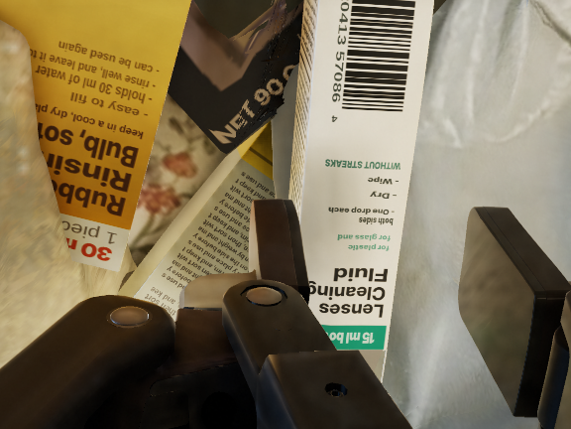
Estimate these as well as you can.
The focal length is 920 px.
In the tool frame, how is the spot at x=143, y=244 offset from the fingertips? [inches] It's 2.1 in left, 2.0 in down and 4.7 in forward in the gripper's frame.
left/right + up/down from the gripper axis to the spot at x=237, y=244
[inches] Go 0.9 in left and 1.7 in down.
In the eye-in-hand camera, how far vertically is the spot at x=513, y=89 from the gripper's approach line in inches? It's 0.5 in up.
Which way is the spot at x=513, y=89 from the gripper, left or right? Right, I think.
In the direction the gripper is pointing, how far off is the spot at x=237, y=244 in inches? Looks like 4.1 in.
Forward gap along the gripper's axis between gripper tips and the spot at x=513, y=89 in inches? 2.8 in from the fingertips.
